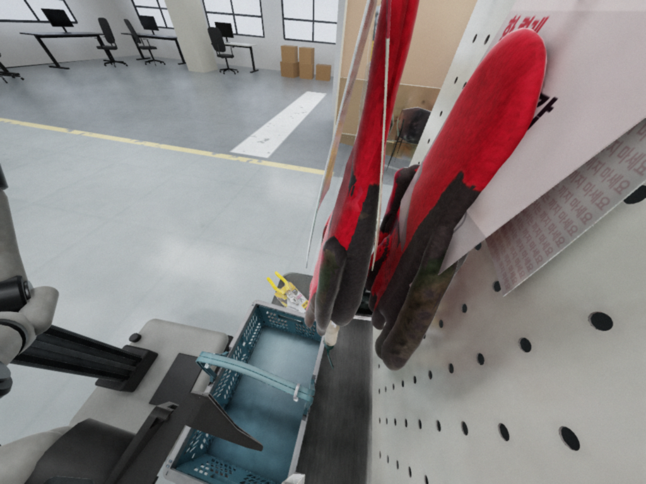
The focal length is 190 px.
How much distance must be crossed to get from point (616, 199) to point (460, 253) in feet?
0.109

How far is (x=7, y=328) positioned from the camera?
230 mm

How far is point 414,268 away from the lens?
93 mm

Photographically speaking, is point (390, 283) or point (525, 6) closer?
point (525, 6)

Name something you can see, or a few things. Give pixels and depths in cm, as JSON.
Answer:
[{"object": "yellow handled pliers", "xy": [287, 297], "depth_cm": 64.0}]

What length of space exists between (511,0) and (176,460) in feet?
2.162

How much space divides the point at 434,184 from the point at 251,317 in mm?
497

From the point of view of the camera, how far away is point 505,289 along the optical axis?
0.264 ft

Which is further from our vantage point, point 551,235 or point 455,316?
point 455,316

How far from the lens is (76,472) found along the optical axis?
12.9 centimetres

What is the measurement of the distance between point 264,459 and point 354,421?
210mm

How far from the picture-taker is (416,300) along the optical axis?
0.086 metres

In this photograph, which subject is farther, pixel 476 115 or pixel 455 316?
pixel 455 316

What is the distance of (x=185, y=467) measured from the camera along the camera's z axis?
0.317 m

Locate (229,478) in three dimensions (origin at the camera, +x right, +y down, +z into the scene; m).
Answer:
(-0.161, 0.409, 0.334)

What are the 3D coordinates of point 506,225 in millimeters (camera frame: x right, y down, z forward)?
(80, -7, 84)

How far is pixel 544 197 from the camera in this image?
2.55 inches

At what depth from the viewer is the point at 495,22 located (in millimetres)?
146
